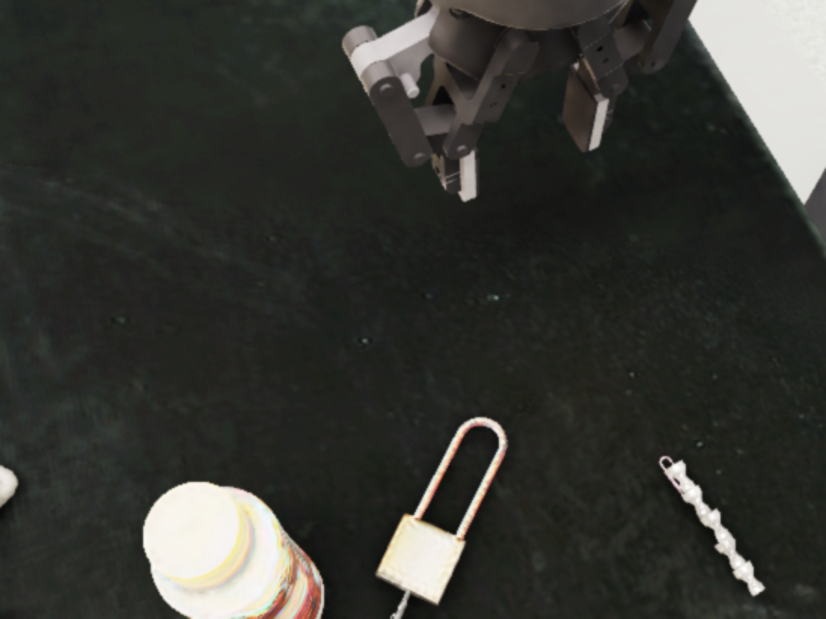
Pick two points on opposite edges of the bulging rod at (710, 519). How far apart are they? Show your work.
Physical size ≈ 7.9 cm
Opposite edges: (674, 464), (759, 593)
Apparent size = √((759 - 674)² + (593 - 464)²) = 154 px
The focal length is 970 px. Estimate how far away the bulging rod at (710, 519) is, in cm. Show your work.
Distance = focal length × physical size / apparent size = 970 × 7.9 / 154 = 49.8 cm
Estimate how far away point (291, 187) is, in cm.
64.3
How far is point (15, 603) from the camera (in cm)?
52.6
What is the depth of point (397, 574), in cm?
51.6
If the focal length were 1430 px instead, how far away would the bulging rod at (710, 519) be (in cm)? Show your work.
Distance = focal length × physical size / apparent size = 1430 × 7.9 / 154 = 73.4 cm
